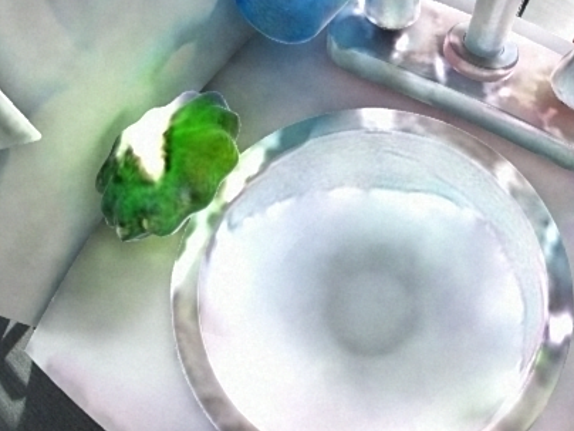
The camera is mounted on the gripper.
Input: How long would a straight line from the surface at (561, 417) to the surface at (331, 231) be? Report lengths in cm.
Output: 14.5 centimeters
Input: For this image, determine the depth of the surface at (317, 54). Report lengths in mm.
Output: 211 millimeters
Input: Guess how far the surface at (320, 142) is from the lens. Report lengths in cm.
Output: 19.0 centimeters
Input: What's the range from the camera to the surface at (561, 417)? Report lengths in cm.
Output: 12.4 centimeters
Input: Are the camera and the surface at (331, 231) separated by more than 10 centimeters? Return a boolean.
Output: True
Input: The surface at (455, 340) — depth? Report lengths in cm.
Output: 19.0 centimeters
